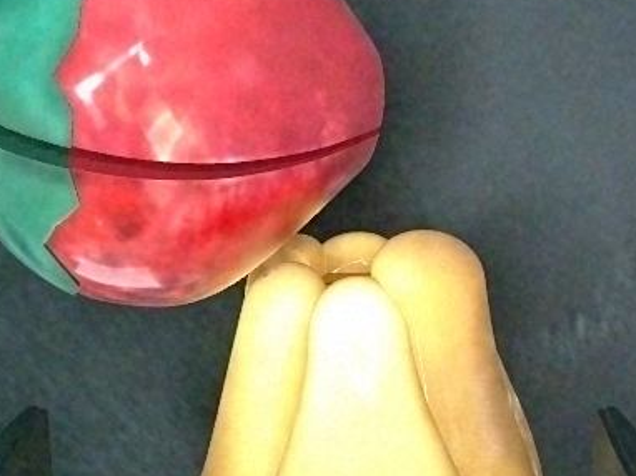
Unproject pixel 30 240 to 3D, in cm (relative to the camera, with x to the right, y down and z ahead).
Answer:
(-3.1, 0.0, 14.0)

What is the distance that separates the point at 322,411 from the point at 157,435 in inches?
2.22

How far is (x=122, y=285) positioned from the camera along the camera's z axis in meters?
0.142

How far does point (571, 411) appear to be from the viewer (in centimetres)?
19.3

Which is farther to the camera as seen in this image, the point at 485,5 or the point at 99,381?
the point at 99,381

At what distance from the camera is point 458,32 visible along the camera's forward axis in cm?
17.3

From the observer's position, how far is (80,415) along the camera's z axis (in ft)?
0.647

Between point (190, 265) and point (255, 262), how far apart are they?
0.010 m

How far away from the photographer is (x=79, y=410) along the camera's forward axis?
0.646 ft

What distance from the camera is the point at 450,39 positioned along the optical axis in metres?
0.174

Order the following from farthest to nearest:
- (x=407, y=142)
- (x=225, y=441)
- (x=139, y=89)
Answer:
(x=407, y=142)
(x=225, y=441)
(x=139, y=89)

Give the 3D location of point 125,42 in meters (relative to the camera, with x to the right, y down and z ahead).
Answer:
(-0.020, -0.020, 0.129)

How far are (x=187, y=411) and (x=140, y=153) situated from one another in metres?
0.073

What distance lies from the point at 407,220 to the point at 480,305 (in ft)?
0.105

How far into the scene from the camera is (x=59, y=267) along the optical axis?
0.464 ft

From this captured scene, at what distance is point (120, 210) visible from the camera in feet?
0.442

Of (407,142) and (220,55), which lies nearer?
(220,55)
